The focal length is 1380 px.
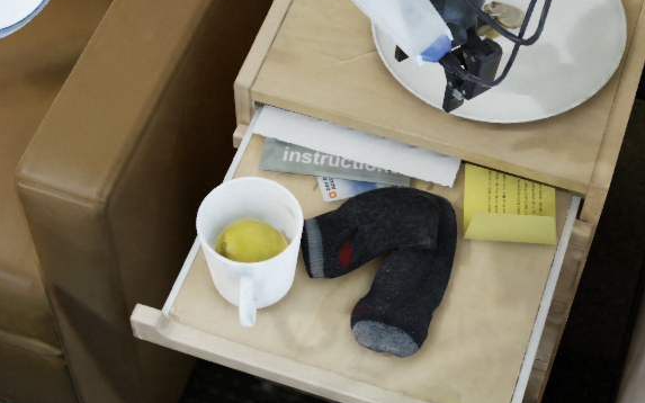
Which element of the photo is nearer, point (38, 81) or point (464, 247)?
point (464, 247)

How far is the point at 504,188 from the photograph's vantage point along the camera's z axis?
1390 mm

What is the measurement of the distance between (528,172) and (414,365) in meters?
0.233

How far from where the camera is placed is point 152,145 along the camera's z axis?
1.480 m

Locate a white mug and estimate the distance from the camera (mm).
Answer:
(244,293), 1216 mm

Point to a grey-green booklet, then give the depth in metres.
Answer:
(275, 157), 1.407 metres

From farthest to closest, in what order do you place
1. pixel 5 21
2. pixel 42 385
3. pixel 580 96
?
pixel 42 385 → pixel 580 96 → pixel 5 21

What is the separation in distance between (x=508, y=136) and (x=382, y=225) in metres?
0.165

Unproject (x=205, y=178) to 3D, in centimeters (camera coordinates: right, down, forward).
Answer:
(-14.7, -2.9, 172.8)

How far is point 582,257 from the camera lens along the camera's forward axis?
56.21 inches

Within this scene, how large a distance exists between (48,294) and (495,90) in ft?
1.859

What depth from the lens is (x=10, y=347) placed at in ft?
5.829

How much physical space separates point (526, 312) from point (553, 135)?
0.621 ft

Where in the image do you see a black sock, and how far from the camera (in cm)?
(392, 213), 133.1 cm

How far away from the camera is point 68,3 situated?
1854mm

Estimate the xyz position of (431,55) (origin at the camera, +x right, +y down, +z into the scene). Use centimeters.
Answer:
(8.8, -11.8, 111.5)

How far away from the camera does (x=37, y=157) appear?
1410mm

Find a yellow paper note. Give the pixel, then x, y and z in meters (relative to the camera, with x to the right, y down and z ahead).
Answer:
(526,216), at (0.196, 0.015, 1.325)

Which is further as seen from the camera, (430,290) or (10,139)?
(10,139)

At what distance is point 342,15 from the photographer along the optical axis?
1470 mm

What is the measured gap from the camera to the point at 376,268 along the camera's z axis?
1.341m
